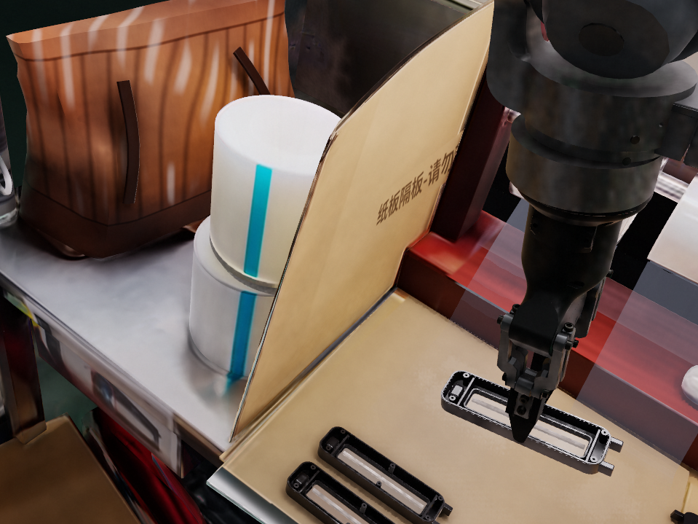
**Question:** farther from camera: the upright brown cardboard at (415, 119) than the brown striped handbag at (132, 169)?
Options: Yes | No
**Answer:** No

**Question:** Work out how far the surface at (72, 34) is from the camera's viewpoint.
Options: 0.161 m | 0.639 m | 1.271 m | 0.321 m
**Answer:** 0.639 m

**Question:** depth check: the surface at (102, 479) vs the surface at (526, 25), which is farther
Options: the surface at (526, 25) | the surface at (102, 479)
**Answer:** the surface at (102, 479)

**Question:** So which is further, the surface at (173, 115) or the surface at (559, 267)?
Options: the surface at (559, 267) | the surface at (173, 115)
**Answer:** the surface at (173, 115)

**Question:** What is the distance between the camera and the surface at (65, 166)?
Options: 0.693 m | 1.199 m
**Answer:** 0.693 m

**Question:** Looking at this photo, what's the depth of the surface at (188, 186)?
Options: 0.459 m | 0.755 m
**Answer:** 0.755 m

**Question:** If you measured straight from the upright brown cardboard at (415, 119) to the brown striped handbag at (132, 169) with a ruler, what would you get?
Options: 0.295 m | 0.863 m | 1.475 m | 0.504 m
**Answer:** 0.295 m

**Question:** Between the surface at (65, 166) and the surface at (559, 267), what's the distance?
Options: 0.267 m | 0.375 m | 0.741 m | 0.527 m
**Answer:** 0.527 m

